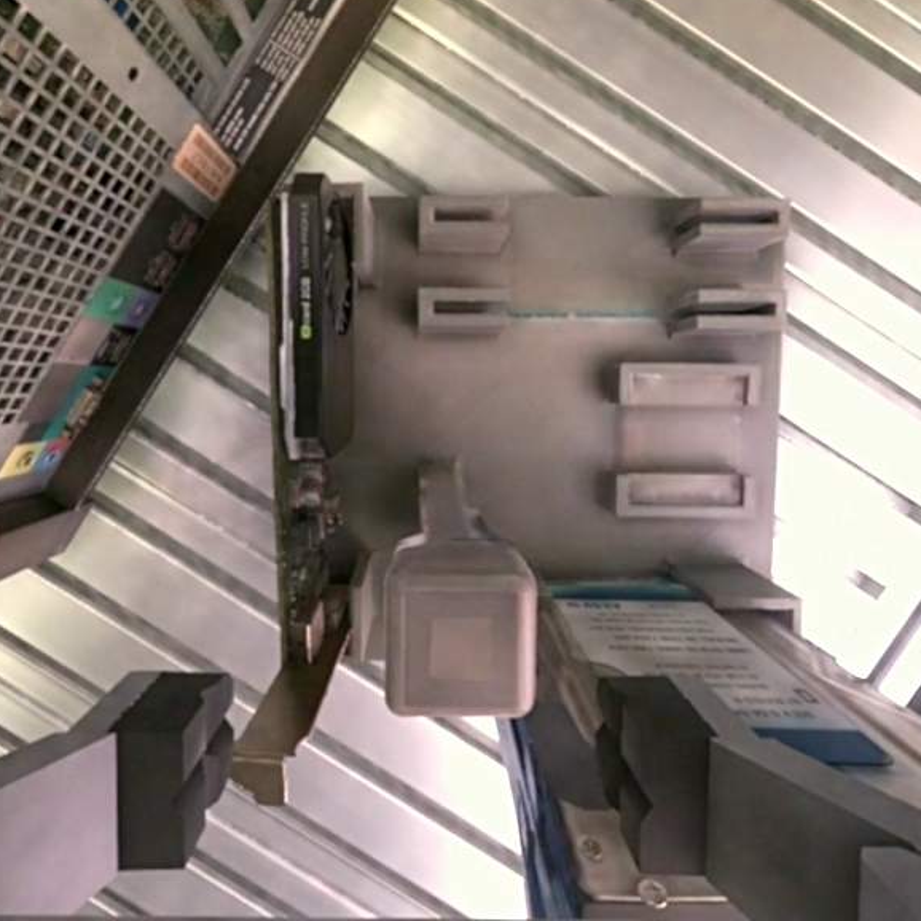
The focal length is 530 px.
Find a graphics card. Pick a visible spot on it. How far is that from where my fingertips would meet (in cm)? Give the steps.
Where the fingertips would meet: at (414, 711), depth ≈ 8.5 cm
Graphics card: at (317, 298), depth ≈ 16.3 cm
Forward = object depth - fingertip depth = 16.3 - 8.5 = 7.8 cm
Right of the fingertips ≈ -3.1 cm
Down from the fingertips ≈ -8.2 cm
Total distance = sqrt(forward^2 + right^2 + down^2) = sqrt(7.8^2 + (-3.1)^2 + (-8.2)^2) = 11.7 cm
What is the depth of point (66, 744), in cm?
6.2
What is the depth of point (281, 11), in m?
0.22
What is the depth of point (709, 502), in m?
0.23
